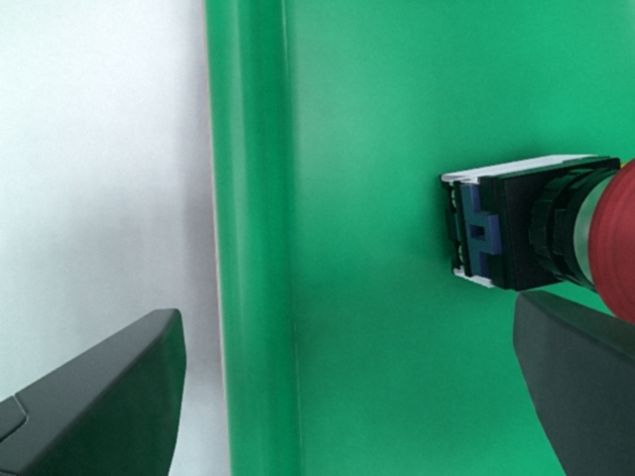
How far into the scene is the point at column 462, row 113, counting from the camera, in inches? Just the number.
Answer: 7.8
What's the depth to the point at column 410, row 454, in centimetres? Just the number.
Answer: 20.6
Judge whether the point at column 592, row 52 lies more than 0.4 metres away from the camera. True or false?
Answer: false
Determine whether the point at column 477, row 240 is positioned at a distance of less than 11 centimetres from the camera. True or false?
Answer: false
